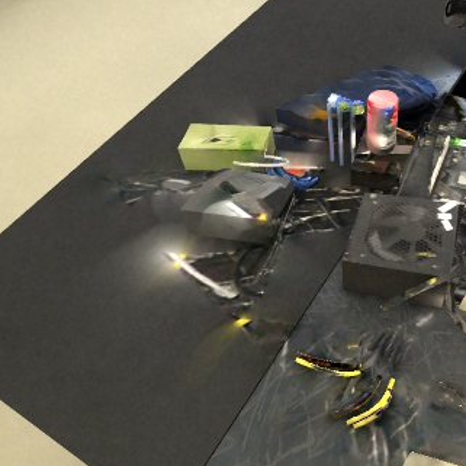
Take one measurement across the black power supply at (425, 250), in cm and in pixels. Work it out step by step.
Physical span ≈ 17.2 cm
Edges: (410, 301), (442, 198)
Span in the image = √((442 - 410)² + (301 - 198)²) = 108 px
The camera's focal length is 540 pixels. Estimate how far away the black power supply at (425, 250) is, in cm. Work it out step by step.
Depth = focal length · physical span / span in the image = 540 · 17.2 / 108 = 86.0 cm
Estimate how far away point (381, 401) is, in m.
0.739
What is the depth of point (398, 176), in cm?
97.5
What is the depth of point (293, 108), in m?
1.114
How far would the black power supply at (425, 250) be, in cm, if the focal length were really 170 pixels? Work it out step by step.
Depth = focal length · physical span / span in the image = 170 · 17.2 / 108 = 27.1 cm
